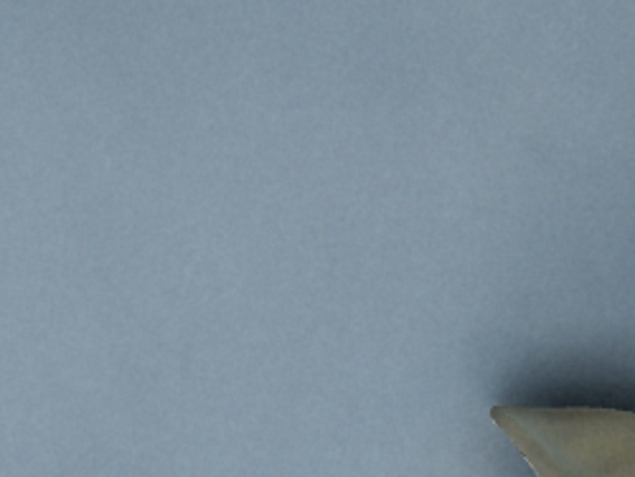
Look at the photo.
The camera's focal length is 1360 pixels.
Quick one: depth of pixel 506,3? Reply in plain English.
Looks like 18 cm.

How far from the camera would you say pixel 201,338 is? Reply in plain English.
I'd say 18 cm.

Pixel 146,475 closer than 40 cm to the lens?
yes

